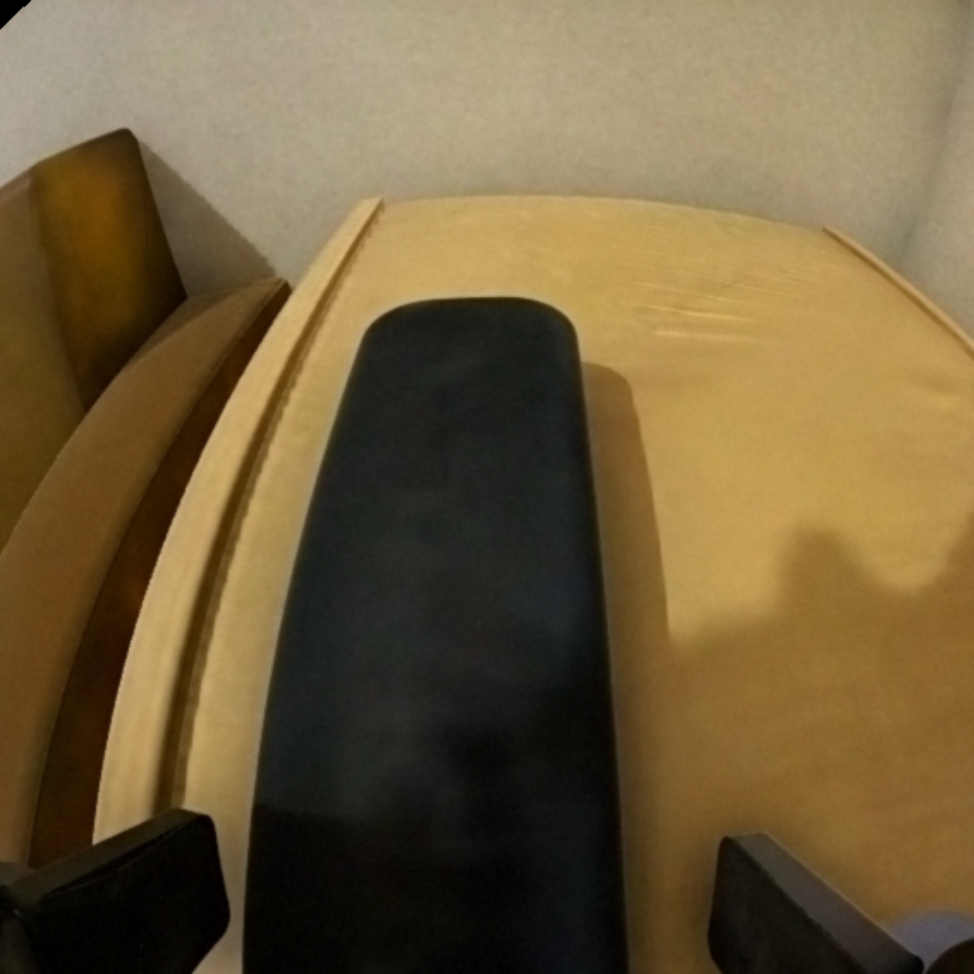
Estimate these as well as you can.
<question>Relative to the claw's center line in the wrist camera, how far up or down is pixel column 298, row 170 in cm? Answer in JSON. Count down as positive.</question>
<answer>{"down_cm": -36.1}</answer>
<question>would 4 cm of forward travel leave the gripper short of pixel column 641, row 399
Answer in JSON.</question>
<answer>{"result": true}</answer>
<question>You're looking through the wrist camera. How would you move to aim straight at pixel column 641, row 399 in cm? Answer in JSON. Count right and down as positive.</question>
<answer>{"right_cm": 4.8, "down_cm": -10.9}</answer>
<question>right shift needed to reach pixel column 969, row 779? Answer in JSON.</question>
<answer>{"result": true}</answer>
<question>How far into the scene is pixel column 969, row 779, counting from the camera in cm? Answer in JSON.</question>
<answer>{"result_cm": 7.5}</answer>
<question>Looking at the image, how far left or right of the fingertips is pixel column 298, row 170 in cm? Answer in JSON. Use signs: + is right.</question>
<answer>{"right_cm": -15.3}</answer>
